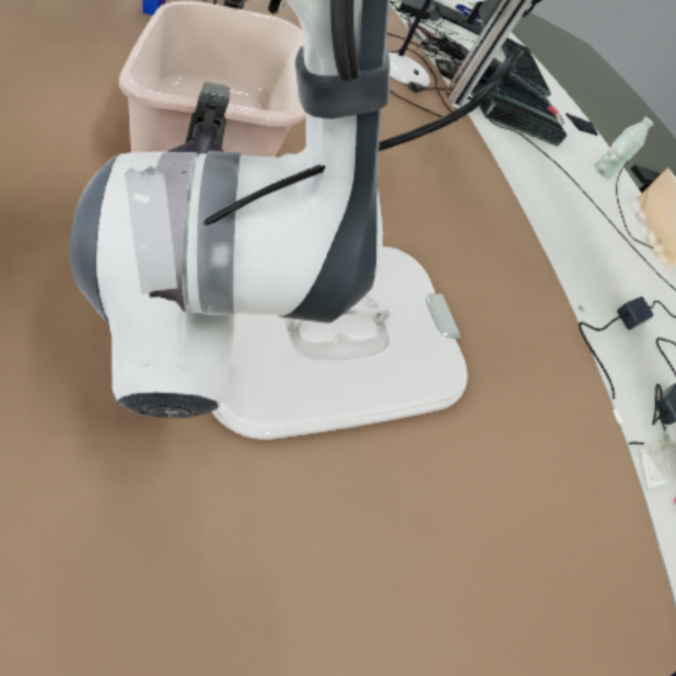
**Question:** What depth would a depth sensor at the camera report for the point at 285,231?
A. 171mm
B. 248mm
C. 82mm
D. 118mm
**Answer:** B.

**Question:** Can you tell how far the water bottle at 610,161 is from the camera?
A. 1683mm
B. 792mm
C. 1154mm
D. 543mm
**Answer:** C.

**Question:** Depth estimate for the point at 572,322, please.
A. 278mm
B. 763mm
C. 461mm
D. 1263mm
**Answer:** B.

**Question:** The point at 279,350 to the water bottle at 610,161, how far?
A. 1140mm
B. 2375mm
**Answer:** A.

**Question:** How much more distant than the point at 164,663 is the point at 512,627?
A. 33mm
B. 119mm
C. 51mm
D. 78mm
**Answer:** B.

